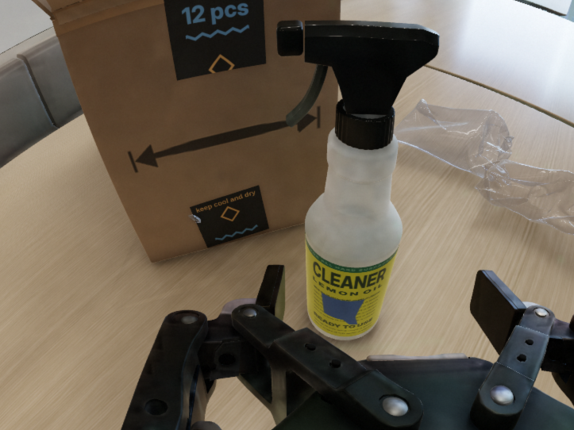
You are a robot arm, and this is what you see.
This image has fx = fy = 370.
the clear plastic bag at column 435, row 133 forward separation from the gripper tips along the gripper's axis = 29.9 cm
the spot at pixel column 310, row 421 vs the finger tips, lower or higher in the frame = lower
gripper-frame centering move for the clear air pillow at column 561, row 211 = 23.5 cm to the right, 1.6 cm down
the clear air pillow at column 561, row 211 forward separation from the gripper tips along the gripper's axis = 17.6 cm
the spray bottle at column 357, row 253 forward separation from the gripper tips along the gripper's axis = 5.4 cm
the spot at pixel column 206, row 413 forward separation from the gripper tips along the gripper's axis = 4.7 cm
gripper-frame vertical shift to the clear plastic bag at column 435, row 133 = 4.6 cm up
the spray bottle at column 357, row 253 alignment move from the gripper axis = 0.4 cm to the left, 1.2 cm down
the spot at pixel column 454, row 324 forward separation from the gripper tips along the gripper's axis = 12.2 cm
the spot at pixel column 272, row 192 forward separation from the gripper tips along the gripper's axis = 19.7 cm
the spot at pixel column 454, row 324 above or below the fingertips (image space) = below
